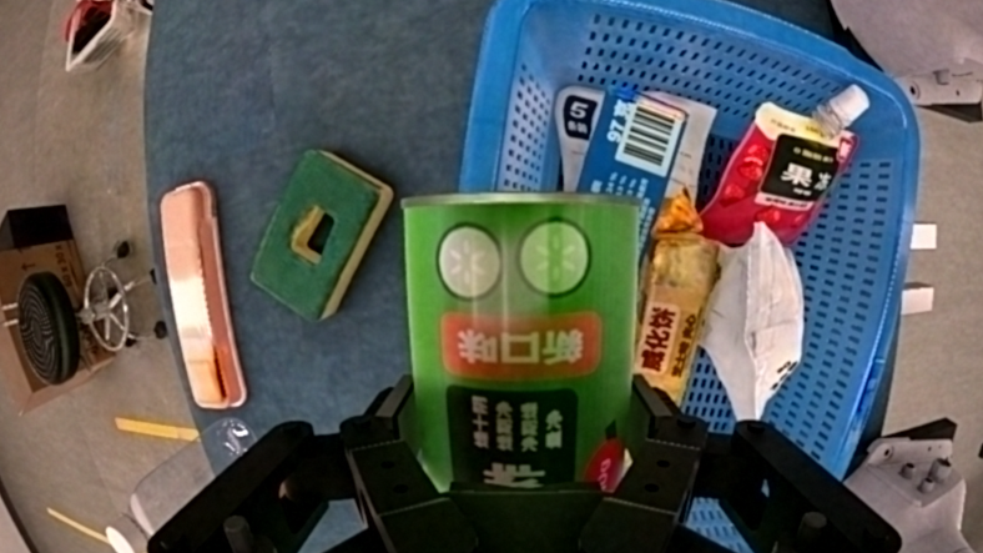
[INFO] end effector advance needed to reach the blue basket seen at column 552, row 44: 0.10 meters
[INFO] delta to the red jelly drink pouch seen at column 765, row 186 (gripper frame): 0.15 meters right; 0.09 meters up; 0.10 meters forward
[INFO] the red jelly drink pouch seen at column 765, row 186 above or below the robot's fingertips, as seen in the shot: above
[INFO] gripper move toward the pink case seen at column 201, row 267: 0.26 meters left; 0.04 meters up; 0.15 meters forward
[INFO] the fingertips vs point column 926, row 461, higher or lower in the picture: higher
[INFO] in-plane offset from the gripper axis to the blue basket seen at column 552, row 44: 0.02 meters right; 0.16 meters up
